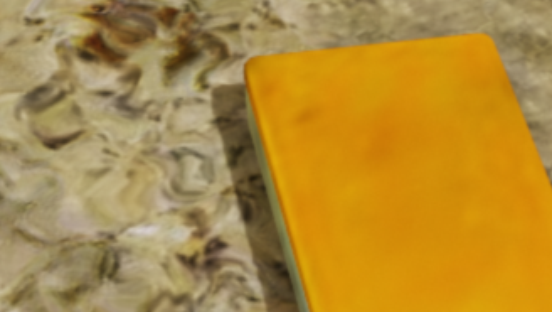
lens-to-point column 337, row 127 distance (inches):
23
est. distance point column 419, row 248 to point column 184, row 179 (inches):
3
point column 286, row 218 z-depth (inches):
22
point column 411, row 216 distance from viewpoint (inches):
22
